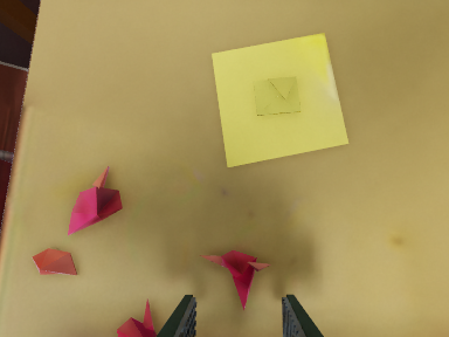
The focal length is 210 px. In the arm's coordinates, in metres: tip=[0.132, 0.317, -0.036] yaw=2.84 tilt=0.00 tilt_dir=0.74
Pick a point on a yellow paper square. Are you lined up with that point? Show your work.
Yellow paper square: pixel (313, 81)
Spot straight below the gripper: (239, 296)
Gap right in the image: about 0.063 m
Gap up in the image: about 0.166 m
Image right, in the arm's axes = (cos(yaw), sin(yaw)) = (cos(2.84), sin(2.84)) = (-0.955, 0.297)
Image up, in the arm's axes = (-sin(yaw), cos(yaw)) = (-0.297, -0.955)
Move = gap right * image right + gap up * image up = 0.063 * (-0.955, 0.297) + 0.166 * (-0.297, -0.955) = (-0.109, -0.140) m
New position = tip + move = (0.132, 0.317) + (-0.109, -0.140) = (0.023, 0.177) m
Distance to move = sqrt((-0.109)^2 + (-0.140)^2) = 0.177 m
Lined up (within 0.02 m)? 0.177 >= 0.02, so no
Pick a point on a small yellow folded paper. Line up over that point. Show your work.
Small yellow folded paper: pixel (277, 94)
Spot straight below the gripper: (239, 296)
Gap right in the image: about 0.032 m
Gap up in the image: about 0.153 m
Image right, in the arm's axes = (cos(yaw), sin(yaw)) = (cos(2.84), sin(2.84)) = (-0.955, 0.297)
Image up, in the arm's axes = (-sin(yaw), cos(yaw)) = (-0.297, -0.955)
Move = gap right * image right + gap up * image up = 0.032 * (-0.955, 0.297) + 0.153 * (-0.297, -0.955) = (-0.076, -0.137) m
New position = tip + move = (0.132, 0.317) + (-0.076, -0.137) = (0.056, 0.180) m
Distance to move = sqrt((-0.076)^2 + (-0.137)^2) = 0.157 m
Already lined up (within 0.02 m)? 0.157 >= 0.02, so no
